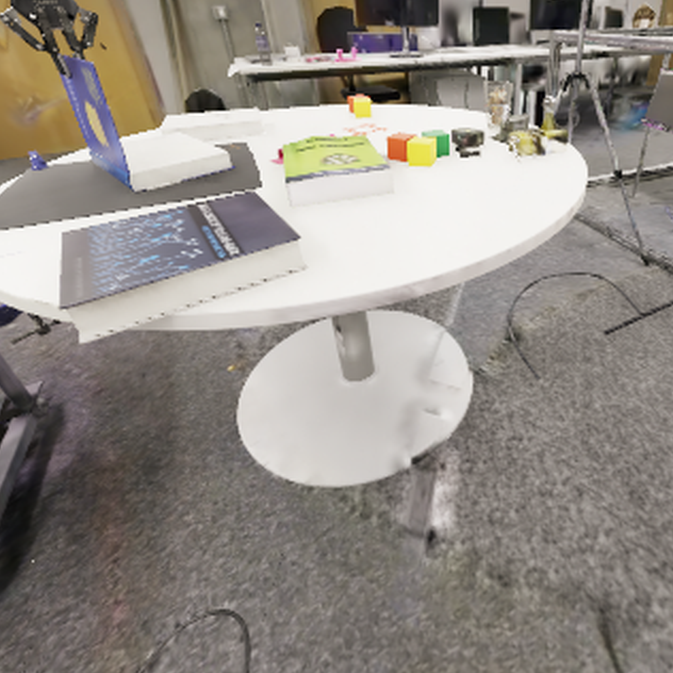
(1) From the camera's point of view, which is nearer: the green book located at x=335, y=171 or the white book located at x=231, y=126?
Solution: The green book.
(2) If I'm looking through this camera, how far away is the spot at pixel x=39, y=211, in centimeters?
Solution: 85.9 cm.
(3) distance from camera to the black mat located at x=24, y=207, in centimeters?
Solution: 88.4 cm.
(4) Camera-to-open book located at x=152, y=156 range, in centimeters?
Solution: 94.0 cm.
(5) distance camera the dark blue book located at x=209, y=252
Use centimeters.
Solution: 54.8 cm.
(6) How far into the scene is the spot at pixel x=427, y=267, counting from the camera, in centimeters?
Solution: 53.6 cm.
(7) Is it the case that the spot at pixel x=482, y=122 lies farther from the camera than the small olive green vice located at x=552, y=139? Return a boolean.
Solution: True
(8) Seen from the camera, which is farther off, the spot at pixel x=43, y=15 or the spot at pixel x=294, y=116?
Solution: The spot at pixel x=294, y=116.
